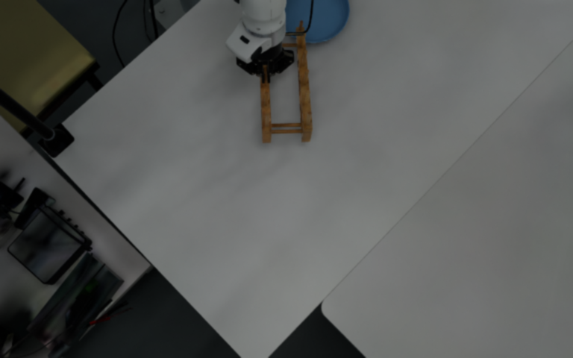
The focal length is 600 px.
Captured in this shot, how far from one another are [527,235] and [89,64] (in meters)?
1.257

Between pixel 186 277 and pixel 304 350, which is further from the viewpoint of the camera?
pixel 304 350

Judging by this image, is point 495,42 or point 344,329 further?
point 495,42

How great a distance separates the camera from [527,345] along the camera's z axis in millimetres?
1458

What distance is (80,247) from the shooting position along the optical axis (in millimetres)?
1490

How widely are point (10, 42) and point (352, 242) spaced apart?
3.616 feet

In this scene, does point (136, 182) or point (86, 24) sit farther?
point (86, 24)

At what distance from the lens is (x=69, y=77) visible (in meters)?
1.668

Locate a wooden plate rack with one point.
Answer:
(265, 106)

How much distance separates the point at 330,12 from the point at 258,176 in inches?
19.59

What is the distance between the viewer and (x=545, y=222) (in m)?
1.524

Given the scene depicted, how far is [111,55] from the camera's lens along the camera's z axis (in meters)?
2.435

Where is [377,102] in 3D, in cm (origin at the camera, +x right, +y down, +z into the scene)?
(24.2, -20.2, 159.1)

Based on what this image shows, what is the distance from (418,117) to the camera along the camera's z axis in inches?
62.28

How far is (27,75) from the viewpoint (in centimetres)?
166.8

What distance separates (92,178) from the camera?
60.73 inches

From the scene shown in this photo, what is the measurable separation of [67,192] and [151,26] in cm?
111.1

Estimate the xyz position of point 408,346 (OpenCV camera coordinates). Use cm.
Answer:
(29.5, 40.5, 145.5)
